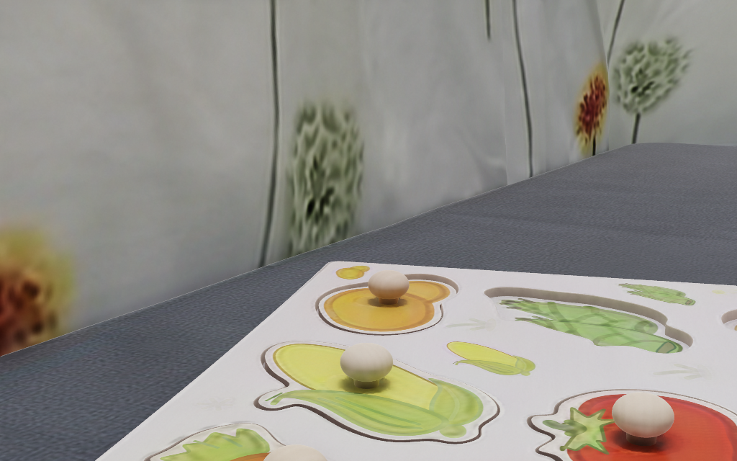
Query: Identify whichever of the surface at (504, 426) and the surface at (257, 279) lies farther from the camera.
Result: surface at (257, 279)
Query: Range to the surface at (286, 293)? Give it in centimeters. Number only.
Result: 38
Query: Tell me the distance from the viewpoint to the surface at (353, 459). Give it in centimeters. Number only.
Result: 21
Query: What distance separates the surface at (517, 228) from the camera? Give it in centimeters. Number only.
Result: 50
